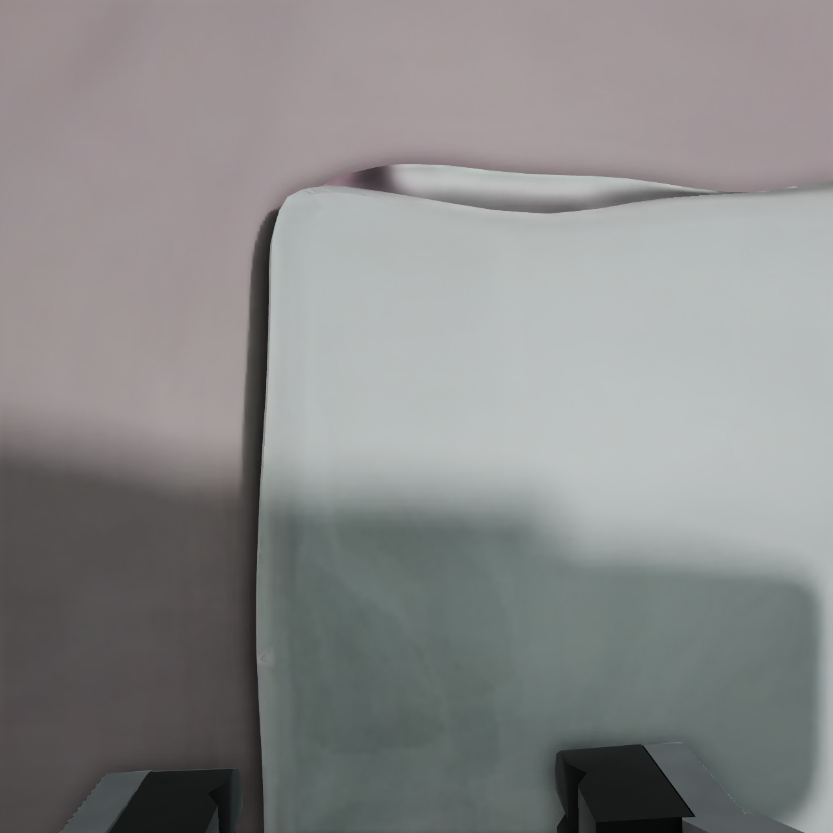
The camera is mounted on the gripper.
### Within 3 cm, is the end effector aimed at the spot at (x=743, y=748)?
nope

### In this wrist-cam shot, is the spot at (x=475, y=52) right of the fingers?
yep

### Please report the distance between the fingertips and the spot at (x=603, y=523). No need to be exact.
approx. 5 cm

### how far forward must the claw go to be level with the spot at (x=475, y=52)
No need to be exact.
approx. 4 cm

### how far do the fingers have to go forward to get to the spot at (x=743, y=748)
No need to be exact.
approx. 2 cm

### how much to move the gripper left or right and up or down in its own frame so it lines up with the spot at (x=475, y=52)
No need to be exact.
right 1 cm, up 11 cm

